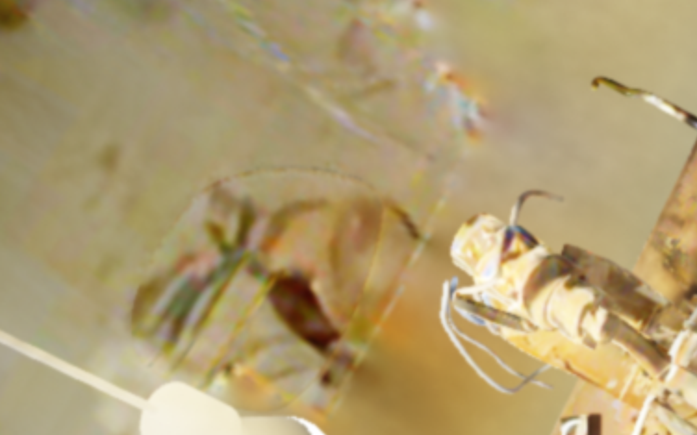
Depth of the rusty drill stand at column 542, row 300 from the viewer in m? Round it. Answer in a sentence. In this image, the depth of the rusty drill stand at column 542, row 300 is roughly 1.7 metres.
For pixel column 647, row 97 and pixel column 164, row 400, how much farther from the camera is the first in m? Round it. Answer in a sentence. The camera's distance to pixel column 647, row 97 is greater than its distance to pixel column 164, row 400 by 0.4 metres.
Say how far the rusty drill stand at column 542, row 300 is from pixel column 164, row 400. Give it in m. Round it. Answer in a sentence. The real-world distance between the rusty drill stand at column 542, row 300 and pixel column 164, row 400 is approximately 0.3 metres.
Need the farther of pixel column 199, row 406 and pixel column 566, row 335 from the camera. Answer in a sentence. Of pixel column 199, row 406 and pixel column 566, row 335, the camera is farther from pixel column 566, row 335.
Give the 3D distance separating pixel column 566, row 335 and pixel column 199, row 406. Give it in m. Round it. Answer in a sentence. Measured point to point, pixel column 566, row 335 and pixel column 199, row 406 are 0.3 metres apart.
